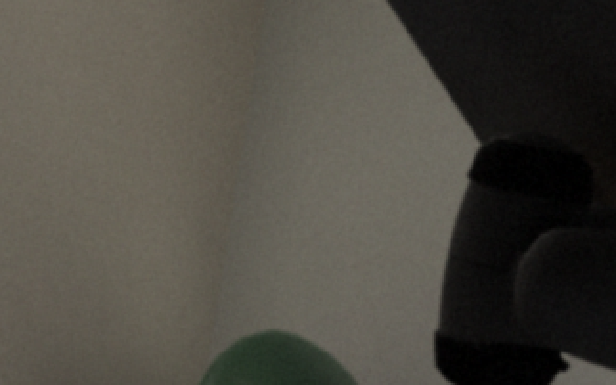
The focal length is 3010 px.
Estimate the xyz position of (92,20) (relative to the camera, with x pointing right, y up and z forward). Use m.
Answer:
(-0.331, 0.265, 4.642)

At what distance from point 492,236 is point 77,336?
195.3cm

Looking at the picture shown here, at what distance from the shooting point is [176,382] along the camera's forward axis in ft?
14.84

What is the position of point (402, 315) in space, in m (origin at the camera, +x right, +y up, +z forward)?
(0.141, -0.182, 4.483)

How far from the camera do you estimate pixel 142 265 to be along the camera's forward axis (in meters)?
4.54

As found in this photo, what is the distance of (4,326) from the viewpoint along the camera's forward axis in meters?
4.11

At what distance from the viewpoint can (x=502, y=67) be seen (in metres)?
2.96

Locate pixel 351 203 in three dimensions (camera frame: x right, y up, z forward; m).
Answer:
(0.068, -0.018, 4.738)

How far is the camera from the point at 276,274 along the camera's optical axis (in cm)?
470.7

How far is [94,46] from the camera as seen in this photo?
4620mm

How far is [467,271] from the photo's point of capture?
2.41 metres

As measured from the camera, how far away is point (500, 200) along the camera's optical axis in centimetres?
240.4

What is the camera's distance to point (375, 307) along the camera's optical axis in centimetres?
452.7
